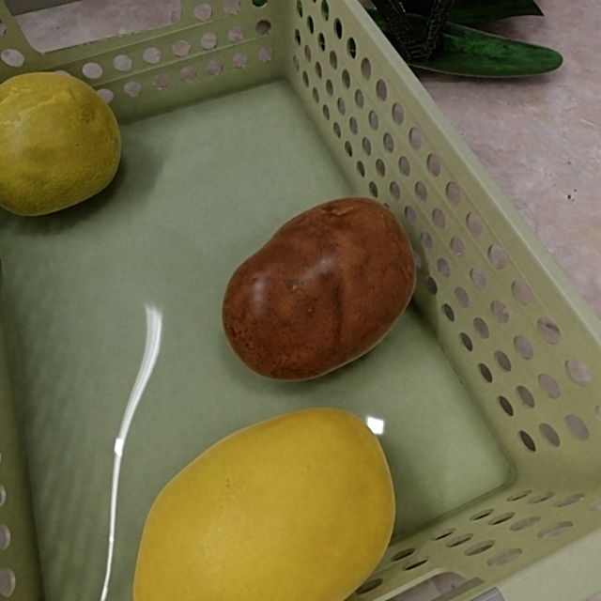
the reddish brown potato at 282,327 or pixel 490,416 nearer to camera The reddish brown potato at 282,327.
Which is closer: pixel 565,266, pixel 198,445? Pixel 198,445.
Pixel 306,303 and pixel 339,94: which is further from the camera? Pixel 339,94.
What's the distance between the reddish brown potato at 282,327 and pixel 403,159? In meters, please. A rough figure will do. Approx. 0.16 meters.
